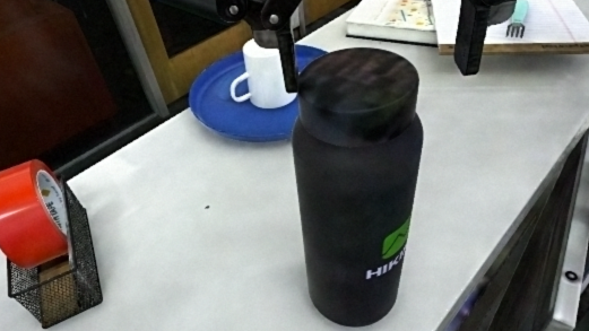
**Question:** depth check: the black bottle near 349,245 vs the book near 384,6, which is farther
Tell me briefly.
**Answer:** The book, it's more distant.

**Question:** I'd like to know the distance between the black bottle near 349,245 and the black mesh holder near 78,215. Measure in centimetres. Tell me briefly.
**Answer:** approx 32.9 cm

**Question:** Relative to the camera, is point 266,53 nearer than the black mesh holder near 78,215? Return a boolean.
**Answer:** false

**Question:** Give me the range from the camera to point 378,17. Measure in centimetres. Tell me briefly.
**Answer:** About 73.7 cm from the camera.

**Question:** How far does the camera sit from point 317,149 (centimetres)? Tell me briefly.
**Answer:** About 24.0 cm.

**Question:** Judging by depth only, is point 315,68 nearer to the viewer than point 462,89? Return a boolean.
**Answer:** true

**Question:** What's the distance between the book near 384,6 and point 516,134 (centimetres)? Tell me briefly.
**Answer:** Approximately 36.9 cm.

